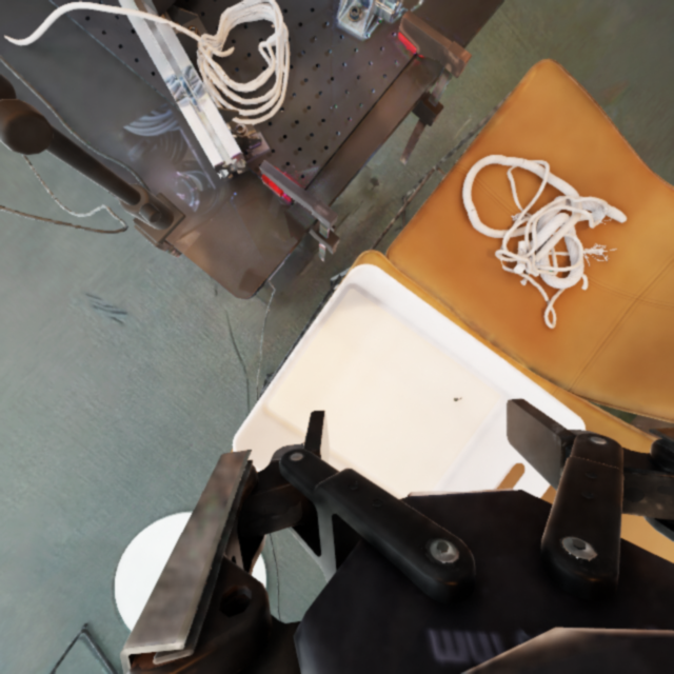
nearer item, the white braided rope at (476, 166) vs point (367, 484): point (367, 484)
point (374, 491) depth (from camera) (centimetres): 8.0
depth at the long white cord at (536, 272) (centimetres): 53.5
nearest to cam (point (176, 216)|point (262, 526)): point (262, 526)
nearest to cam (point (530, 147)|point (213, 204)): point (213, 204)
